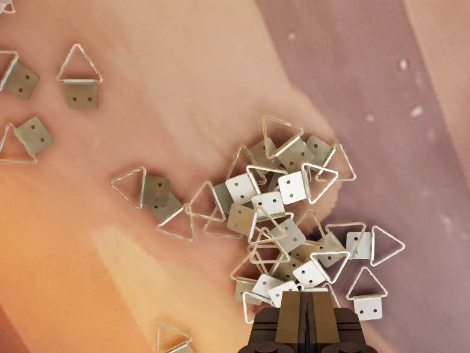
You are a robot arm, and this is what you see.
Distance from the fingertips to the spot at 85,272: 7.1 inches.
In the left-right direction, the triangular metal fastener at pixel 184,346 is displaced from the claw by 2.5 inches to the left.
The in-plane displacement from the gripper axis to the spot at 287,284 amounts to 0.3 inches to the left and 1.1 inches down.
